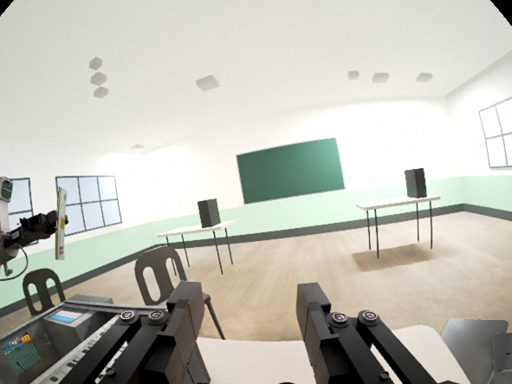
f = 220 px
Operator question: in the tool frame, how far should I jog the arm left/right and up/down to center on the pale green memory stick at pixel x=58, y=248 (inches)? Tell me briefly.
Move 13.1 inches left and 2.3 inches down.
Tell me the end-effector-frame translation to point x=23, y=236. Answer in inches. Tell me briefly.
Shift 15.7 inches left, 1.2 inches down and 5.9 inches forward.
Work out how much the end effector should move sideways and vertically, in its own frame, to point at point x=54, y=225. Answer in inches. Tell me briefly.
It's 14.6 inches left and 1.0 inches down.
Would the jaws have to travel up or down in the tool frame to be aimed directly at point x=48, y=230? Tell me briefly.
Go down.
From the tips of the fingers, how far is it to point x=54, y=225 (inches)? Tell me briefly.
Point x=54, y=225 sits 16.9 inches from the gripper's fingertips.
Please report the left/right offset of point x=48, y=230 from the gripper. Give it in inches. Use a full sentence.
The left-right offset of point x=48, y=230 with respect to the end effector is 15.5 inches left.
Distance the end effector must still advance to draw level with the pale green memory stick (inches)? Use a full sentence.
Ignoring sideways offset, the pale green memory stick is ahead of the fingertips along the tool axis by 7.2 inches.
